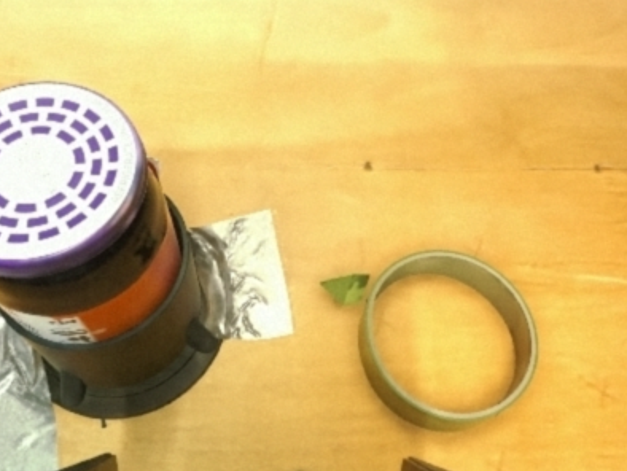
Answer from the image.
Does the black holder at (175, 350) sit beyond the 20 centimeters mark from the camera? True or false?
true
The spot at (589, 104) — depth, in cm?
38 centimeters
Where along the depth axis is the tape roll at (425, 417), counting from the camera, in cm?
27 centimeters
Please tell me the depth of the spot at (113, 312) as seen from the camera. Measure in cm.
21 centimeters
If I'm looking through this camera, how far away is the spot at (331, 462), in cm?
28 centimeters
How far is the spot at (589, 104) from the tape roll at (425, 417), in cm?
23 centimeters
